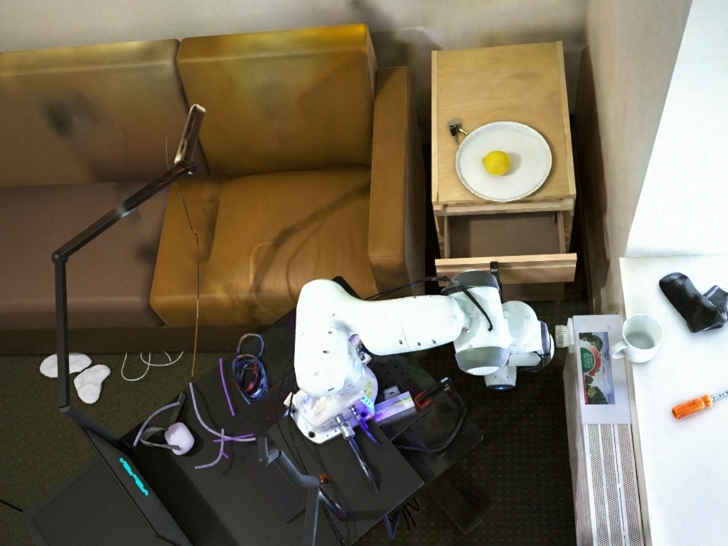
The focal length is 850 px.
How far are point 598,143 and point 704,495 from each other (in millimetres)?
1110

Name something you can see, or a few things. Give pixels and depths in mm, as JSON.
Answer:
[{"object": "orange screwdriver", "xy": [688, 409], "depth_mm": 1928}, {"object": "white mug", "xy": [643, 333], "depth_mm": 2040}, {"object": "white irregular blob", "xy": [94, 380], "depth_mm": 3099}, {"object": "yellow lemon", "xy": [498, 166], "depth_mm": 2319}]

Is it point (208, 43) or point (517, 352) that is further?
point (208, 43)

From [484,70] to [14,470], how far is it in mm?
2123

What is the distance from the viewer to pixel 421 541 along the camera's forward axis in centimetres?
265.1

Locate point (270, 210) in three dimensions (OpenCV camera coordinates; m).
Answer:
(-0.304, -0.202, 2.757)

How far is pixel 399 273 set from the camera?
240.3 centimetres

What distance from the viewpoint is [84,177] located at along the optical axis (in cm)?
293.1

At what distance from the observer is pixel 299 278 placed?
2.629 m

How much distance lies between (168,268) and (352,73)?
2.803 ft

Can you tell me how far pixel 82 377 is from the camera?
3.124 meters

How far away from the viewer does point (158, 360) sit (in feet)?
10.229

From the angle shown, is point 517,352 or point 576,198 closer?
point 517,352

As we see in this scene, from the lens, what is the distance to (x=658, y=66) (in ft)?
5.422

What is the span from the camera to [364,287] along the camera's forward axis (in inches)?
101.93

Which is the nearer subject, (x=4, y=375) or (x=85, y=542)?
(x=85, y=542)

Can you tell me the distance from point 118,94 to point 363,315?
140.2 centimetres

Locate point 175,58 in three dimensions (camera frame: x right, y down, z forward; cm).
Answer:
(-58.1, -66.0, 260.7)
